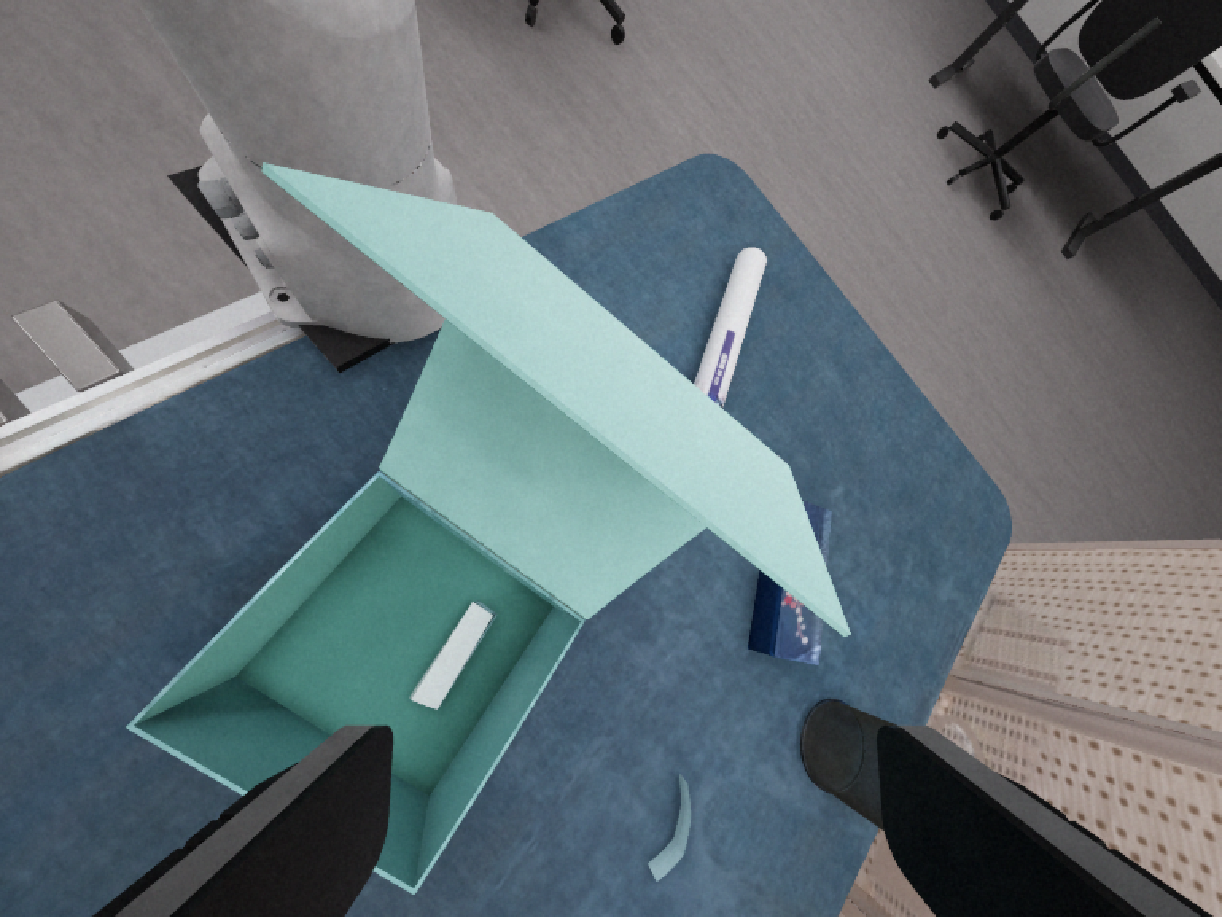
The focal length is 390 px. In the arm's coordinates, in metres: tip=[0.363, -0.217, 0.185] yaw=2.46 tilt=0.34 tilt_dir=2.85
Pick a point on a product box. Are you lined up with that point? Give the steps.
Product box: pixel (548, 470)
Going straight down, the gripper lands at: (514, 597)
Gap right in the picture ≈ 0.001 m
Gap up in the picture ≈ 0.081 m
Picture right, in the arm's axes = (cos(yaw), sin(yaw)) = (cos(2.46), sin(2.46)) = (-0.777, 0.630)
Picture up, in the arm's axes = (-sin(yaw), cos(yaw)) = (-0.630, -0.777)
Move = gap right × picture right + gap up × picture up = 0.001 × (-0.777, 0.630) + 0.081 × (-0.630, -0.777) = (-0.052, -0.062) m
Goal = tip + move = (0.363, -0.217) + (-0.052, -0.062) = (0.311, -0.279) m
Distance to move = √((-0.052)² + (-0.062)²) = 0.081 m
Lined up (within 0.02 m)? 0.081 ≥ 0.02, so no
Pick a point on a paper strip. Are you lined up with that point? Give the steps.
Paper strip: pixel (667, 857)
Going straight down, the gripper lands at: (514, 597)
Gap right in the picture ≈ 0.135 m
Gap up in the picture ≈ -0.205 m
Picture right, in the arm's axes = (cos(yaw), sin(yaw)) = (cos(2.46), sin(2.46)) = (-0.777, 0.630)
Picture up, in the arm's axes = (-sin(yaw), cos(yaw)) = (-0.630, -0.777)
Move = gap right × picture right + gap up × picture up = 0.135 × (-0.777, 0.630) + (-0.205) × (-0.630, -0.777) = (0.024, 0.244) m
Goal = tip + move = (0.363, -0.217) + (0.024, 0.244) = (0.387, 0.027) m
Distance to move = √(0.024² + 0.244²) = 0.245 m
Lined up (within 0.02 m)? 0.245 ≥ 0.02, so no
